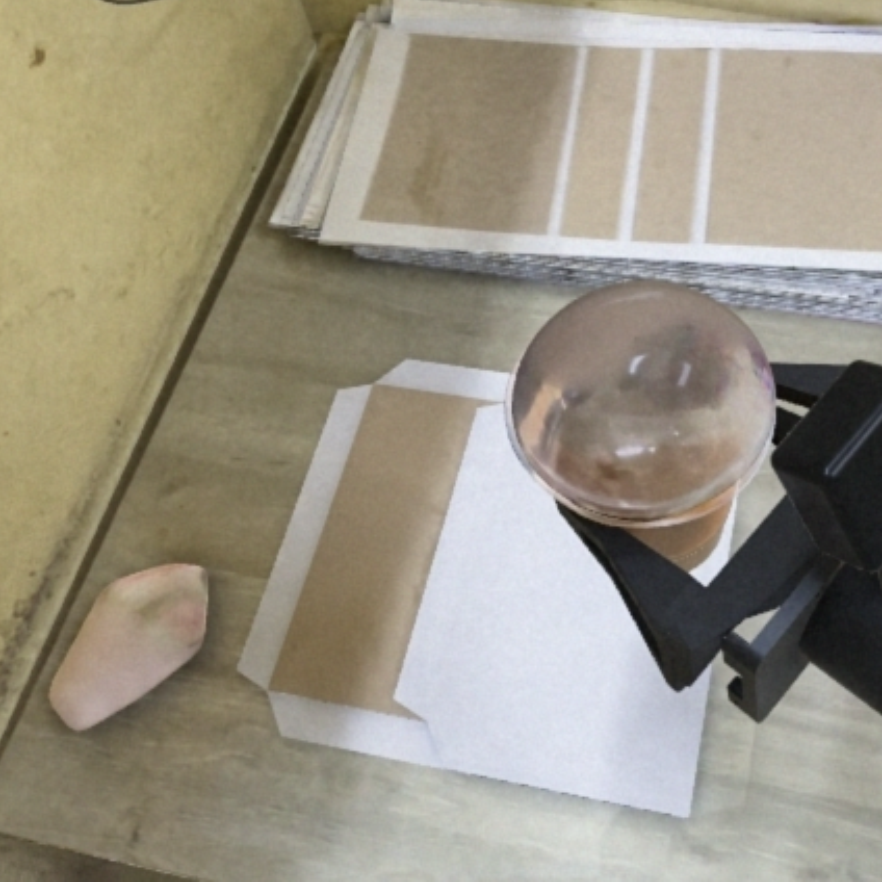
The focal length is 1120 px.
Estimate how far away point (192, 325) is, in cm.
79.8
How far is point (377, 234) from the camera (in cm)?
75.2
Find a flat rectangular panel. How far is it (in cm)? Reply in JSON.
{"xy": [618, 165], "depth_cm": 77.1}
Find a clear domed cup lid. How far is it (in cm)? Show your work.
Position in the image: (641, 406)
Edge pixels: (534, 332), (752, 477)
Span in the image = sqrt((752 - 534)^2 + (477 - 332)^2) = 262 px
True span: about 8.5 cm
Distance = focal length * true span / span in the image = 1120 * 8.5 / 262 = 36.3 cm
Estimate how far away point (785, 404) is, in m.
0.731
